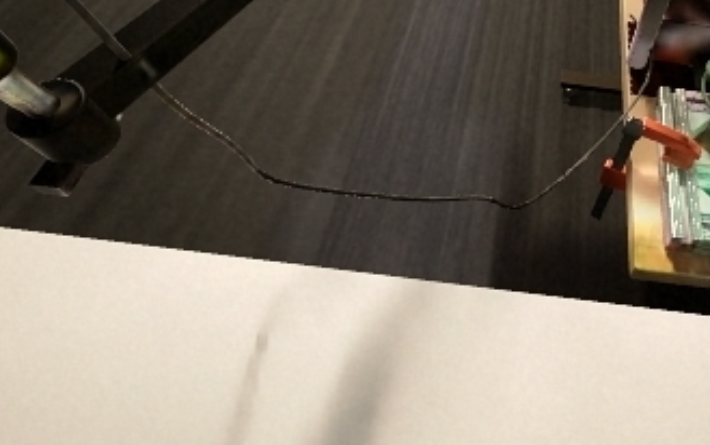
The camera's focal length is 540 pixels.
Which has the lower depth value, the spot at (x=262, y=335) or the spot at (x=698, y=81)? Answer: the spot at (x=262, y=335)
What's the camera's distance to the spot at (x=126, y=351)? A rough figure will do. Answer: 53 cm
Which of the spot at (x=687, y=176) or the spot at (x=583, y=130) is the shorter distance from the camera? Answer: the spot at (x=687, y=176)
